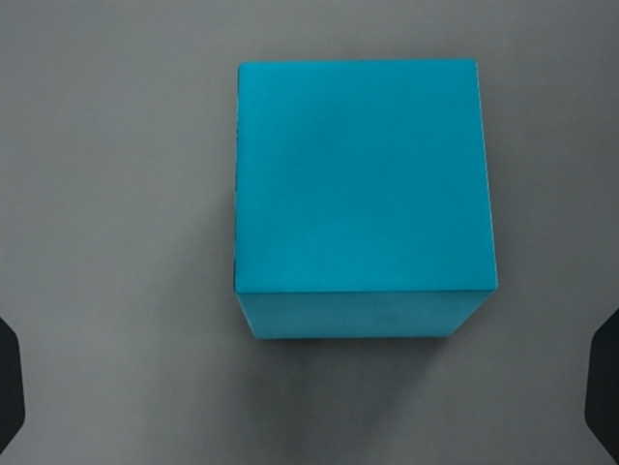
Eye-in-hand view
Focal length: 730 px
Is the point at (288,212) nearer the camera than the point at (92,131), or is it the reverse?
(A) the point at (288,212)
(B) the point at (92,131)
A

Tell which is farther away: the point at (67,232) or the blue cube @ (394,207).
(A) the blue cube @ (394,207)
(B) the point at (67,232)
B

Has the point at (237,301) got more than 0.36 m of space between it and the camera?
(A) Yes
(B) No
B

Estimate the camera's range to the point at (344,167).
(A) 0.05 m
(B) 0.12 m
B

How far does the point at (294,346) lie from the point of view of this shot?
(A) 0.04 m
(B) 0.06 m
(C) 0.15 m
(D) 0.09 m
C

What's the distance from my viewpoint to the point at (201,163)?
(A) 0.16 m
(B) 0.30 m
A

